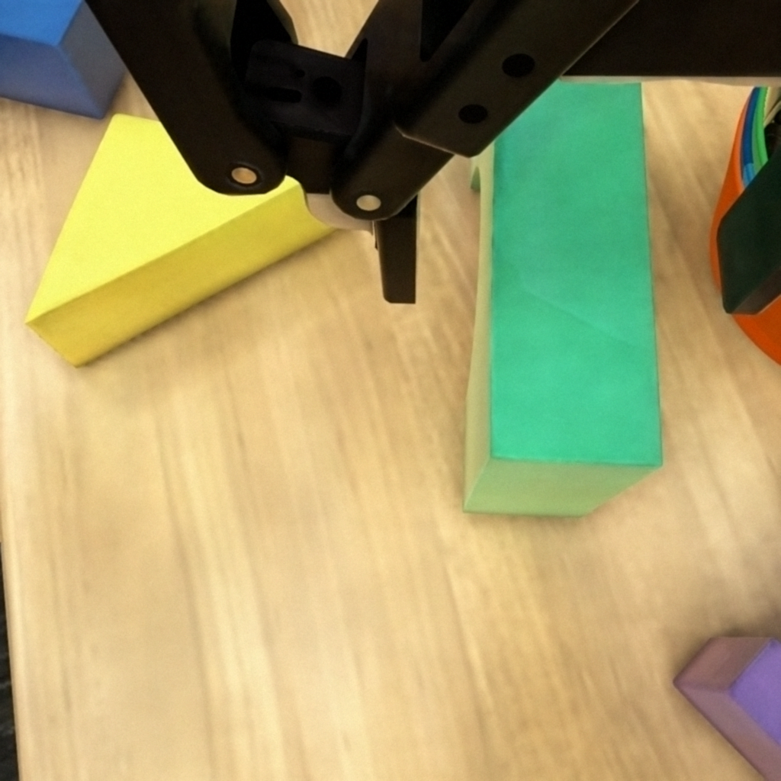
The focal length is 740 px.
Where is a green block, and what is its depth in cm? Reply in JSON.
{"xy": [582, 448], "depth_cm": 15.7}
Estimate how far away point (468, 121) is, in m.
0.089
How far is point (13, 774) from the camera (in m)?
1.111
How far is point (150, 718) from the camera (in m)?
0.212
